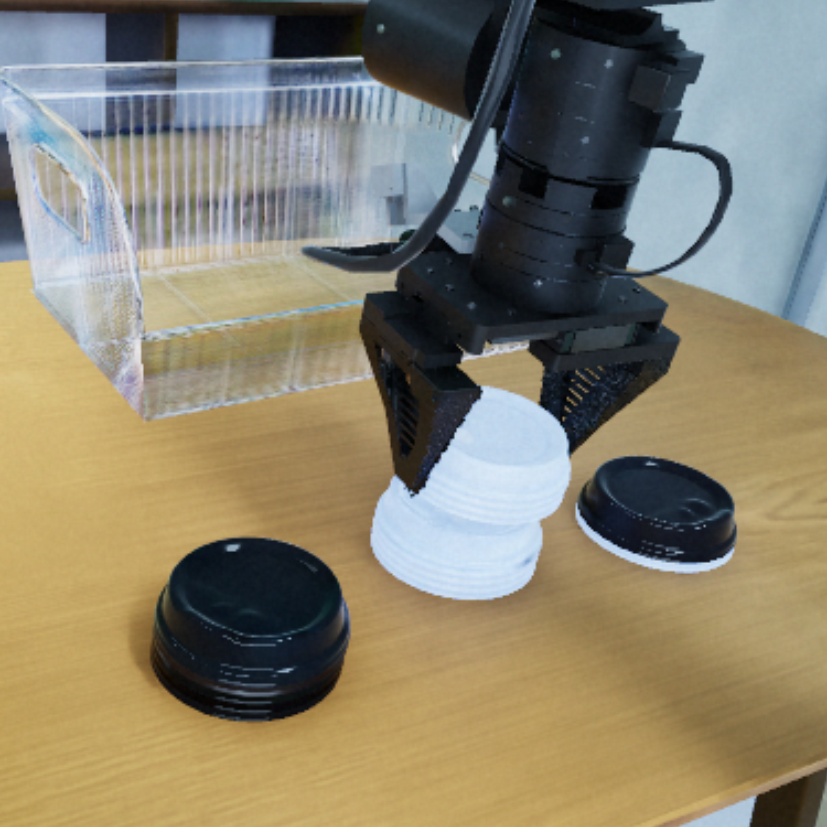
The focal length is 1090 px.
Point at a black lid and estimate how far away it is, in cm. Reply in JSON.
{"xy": [658, 528], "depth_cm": 54.0}
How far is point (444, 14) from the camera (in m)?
0.43
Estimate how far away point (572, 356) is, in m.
0.45
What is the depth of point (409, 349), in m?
0.45
